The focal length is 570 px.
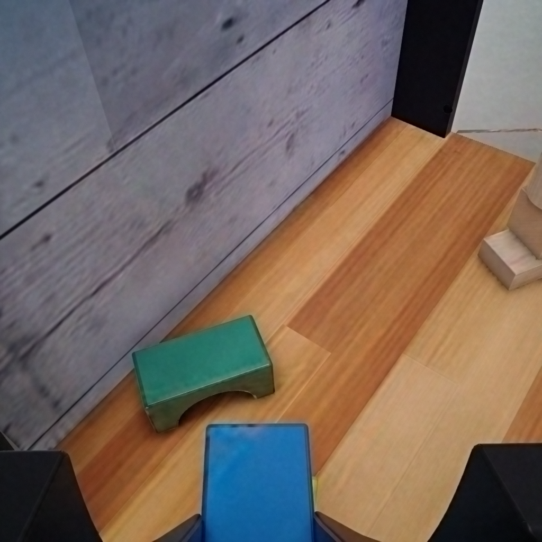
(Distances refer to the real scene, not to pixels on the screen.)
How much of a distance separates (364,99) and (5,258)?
0.843ft

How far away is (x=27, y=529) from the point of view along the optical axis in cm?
4.3

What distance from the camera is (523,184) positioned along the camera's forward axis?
369 millimetres

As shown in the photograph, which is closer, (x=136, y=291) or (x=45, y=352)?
(x=45, y=352)

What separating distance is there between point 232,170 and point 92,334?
0.341ft

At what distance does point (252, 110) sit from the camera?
0.275 meters

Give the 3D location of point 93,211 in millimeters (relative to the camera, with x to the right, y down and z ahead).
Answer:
(-68, -23, 219)

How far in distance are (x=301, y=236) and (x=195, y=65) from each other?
14.4 cm

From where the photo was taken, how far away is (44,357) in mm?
234

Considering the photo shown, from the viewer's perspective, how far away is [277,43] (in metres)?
0.265

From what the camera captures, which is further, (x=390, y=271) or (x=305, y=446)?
(x=390, y=271)

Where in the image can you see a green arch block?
(184,377)

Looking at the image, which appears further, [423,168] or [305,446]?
[423,168]

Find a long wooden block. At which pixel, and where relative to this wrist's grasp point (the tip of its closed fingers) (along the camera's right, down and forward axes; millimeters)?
(515, 274), offset (136, -67, 151)

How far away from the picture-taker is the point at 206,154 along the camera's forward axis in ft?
0.855

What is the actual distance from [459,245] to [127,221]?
0.200 meters

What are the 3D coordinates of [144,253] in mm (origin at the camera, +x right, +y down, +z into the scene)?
(-57, -8, 257)

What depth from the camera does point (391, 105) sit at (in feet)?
1.358

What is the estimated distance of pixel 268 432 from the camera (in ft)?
0.519
